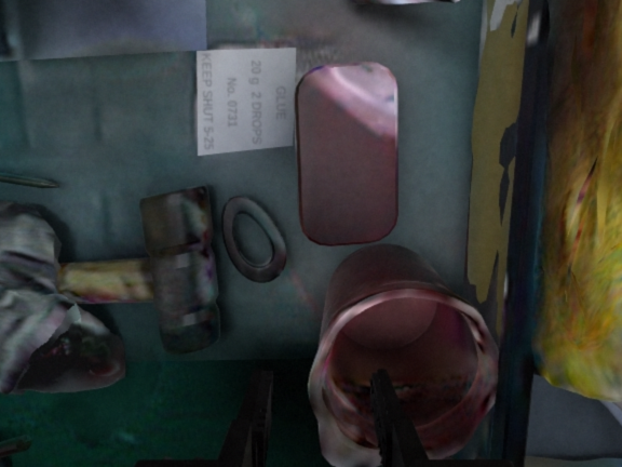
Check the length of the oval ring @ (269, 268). My estimate is 4.7 cm.
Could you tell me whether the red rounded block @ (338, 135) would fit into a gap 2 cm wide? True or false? False.
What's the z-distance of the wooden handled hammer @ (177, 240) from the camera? Roughly 22.8 cm.
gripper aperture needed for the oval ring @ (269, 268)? I'd put it at 2.8 cm.
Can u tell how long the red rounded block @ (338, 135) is close to 8.1 cm
